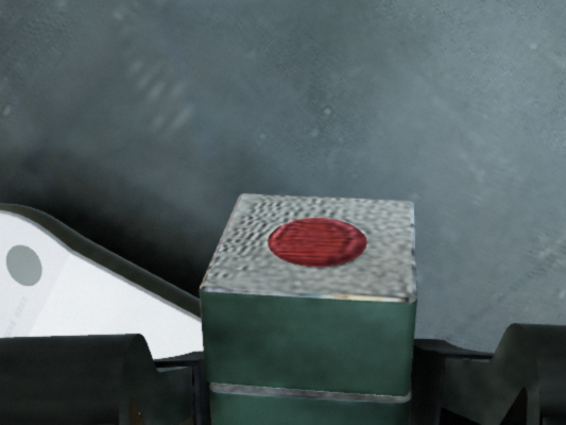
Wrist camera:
How far is the spot at column 280, row 115 from me, looking through this camera?
=> About 24.4 cm.
Depth estimate for the green sushi roll block at column 352, row 256, please.
=> About 13.9 cm.
For this image, determine the depth of the spot at column 87, row 360.
=> About 10.0 cm.
Of the spot at column 353, row 256 and the spot at column 69, row 375, which is a longer way from the camera?
=> The spot at column 353, row 256.
Looking at this photo, what's the depth of the spot at column 17, row 173?
=> About 26.3 cm.
Between the spot at column 16, row 417 and the spot at column 112, row 63, which is at greater depth?
=> The spot at column 112, row 63.
Measure how far the spot at column 69, row 375 and the spot at column 353, row 256 are from each other.
=> About 5.8 cm.
